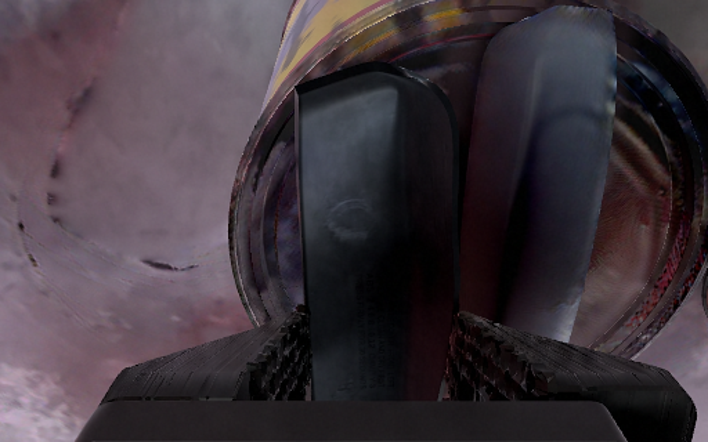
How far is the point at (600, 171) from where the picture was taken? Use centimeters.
Somewhere near 16.4 centimeters.
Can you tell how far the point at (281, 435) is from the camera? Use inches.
2.9 inches or so.
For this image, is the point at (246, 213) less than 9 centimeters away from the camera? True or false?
False.
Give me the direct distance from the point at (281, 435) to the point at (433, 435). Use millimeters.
Approximately 19 millimeters.
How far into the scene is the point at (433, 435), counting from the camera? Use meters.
That's 0.074 meters.
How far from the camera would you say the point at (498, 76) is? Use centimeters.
About 15.7 centimeters from the camera.
